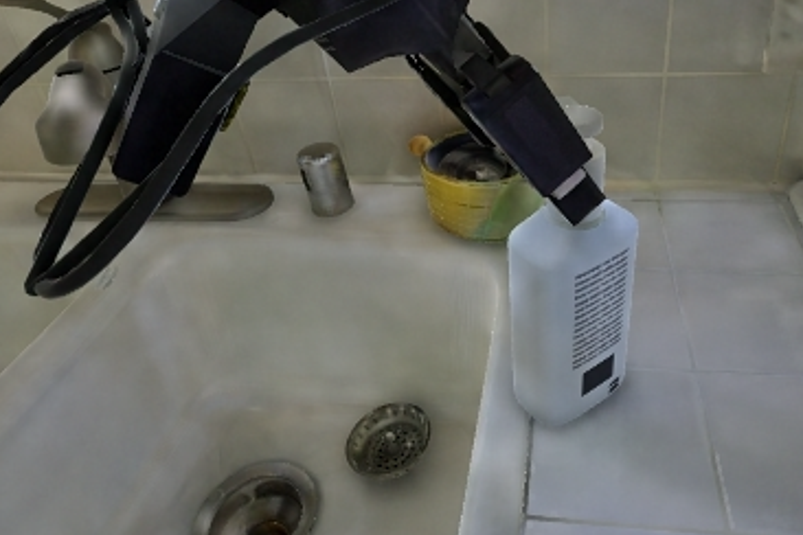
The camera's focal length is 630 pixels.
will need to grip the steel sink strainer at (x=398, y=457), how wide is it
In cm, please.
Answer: about 7.8 cm
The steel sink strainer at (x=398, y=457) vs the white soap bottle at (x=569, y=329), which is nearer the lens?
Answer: the white soap bottle
